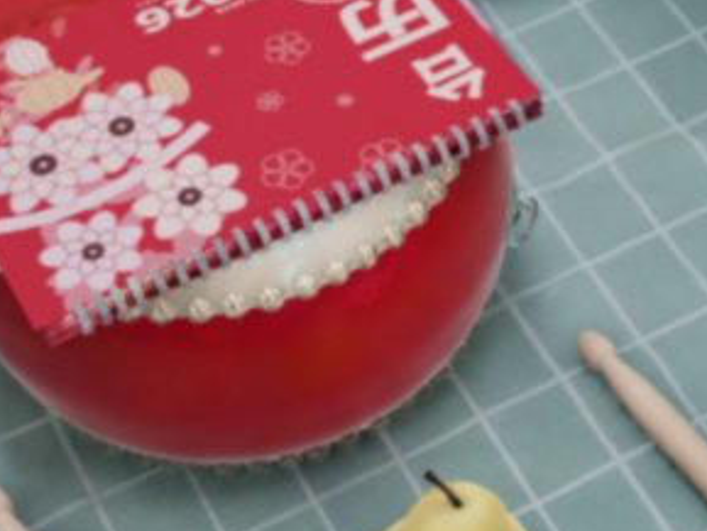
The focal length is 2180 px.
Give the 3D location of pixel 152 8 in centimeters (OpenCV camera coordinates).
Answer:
(-8.2, -10.5, 90.1)

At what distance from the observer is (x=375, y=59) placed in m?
0.870

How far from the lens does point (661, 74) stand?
3.429 ft

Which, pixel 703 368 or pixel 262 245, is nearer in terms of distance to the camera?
pixel 262 245

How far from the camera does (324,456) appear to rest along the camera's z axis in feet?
3.016

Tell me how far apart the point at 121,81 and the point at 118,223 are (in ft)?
0.237

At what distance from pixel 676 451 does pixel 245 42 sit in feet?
0.799

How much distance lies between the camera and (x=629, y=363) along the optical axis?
3.093ft

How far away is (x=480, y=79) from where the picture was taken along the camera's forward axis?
859mm

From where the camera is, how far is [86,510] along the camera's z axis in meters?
0.929

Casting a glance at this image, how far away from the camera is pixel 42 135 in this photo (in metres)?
0.864

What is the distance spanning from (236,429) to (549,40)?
0.295 meters

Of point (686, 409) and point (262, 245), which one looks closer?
point (262, 245)

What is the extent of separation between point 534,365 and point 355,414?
0.316 feet

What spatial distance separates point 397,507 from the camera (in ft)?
2.997

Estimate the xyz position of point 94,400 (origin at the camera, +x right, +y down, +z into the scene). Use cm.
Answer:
(-10.2, 5.3, 87.7)

